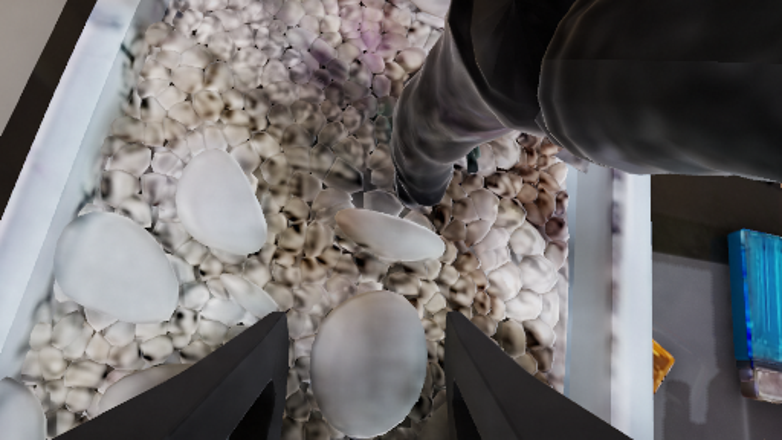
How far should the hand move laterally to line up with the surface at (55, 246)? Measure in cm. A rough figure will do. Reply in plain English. The left-right offset of the surface at (55, 246) with respect to the end effector is 7 cm to the left.
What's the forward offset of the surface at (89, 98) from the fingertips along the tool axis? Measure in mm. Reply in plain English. Measured along the approach axis, the fingertips are short of the surface at (89, 98) by 28 mm.
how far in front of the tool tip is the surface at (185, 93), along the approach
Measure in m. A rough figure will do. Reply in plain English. Ignoring sideways offset, the surface at (185, 93) is ahead of the fingertips along the gripper's pointing direction by 0.04 m.
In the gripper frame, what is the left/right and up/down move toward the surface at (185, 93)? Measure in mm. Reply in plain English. To line the gripper up with the surface at (185, 93) in its own frame, it should move 48 mm to the left and 44 mm up.
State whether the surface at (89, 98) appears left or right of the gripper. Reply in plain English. To center on the surface at (89, 98), the arm must translate left.
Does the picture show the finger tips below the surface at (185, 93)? Yes.
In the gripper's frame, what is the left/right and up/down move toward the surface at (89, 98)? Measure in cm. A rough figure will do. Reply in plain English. The sideways and vertical offset from the gripper's axis to the surface at (89, 98) is 6 cm to the left and 5 cm up.
